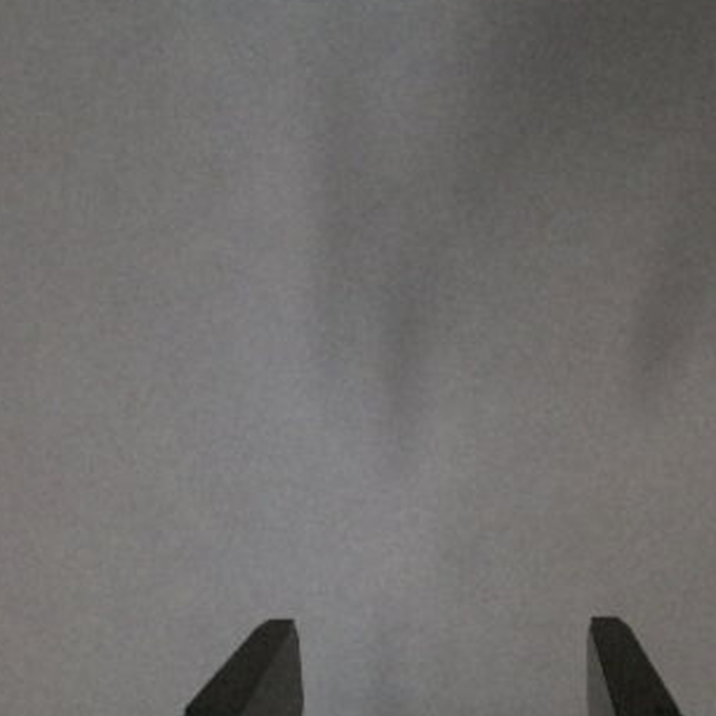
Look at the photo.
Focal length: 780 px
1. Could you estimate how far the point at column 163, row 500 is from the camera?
Estimated at 0.235 m.
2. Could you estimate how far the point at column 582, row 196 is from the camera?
Estimated at 0.201 m.
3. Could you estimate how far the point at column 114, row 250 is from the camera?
Estimated at 0.222 m.
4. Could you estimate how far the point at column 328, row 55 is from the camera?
Estimated at 0.204 m.
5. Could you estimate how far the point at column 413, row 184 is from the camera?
Estimated at 0.207 m.
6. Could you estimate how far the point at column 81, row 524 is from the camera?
Estimated at 0.241 m.
